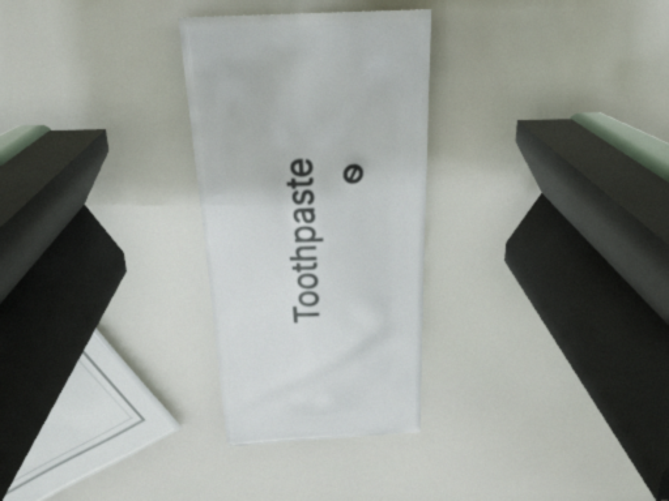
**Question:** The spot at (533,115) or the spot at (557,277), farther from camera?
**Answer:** the spot at (533,115)

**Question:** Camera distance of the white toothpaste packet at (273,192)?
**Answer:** 11.9 cm

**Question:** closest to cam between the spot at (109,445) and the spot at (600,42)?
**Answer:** the spot at (600,42)

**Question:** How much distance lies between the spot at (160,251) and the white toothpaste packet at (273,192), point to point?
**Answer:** 2.5 cm

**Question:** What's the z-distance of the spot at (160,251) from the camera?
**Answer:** 12.7 cm

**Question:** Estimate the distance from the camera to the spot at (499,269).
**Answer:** 13.1 cm

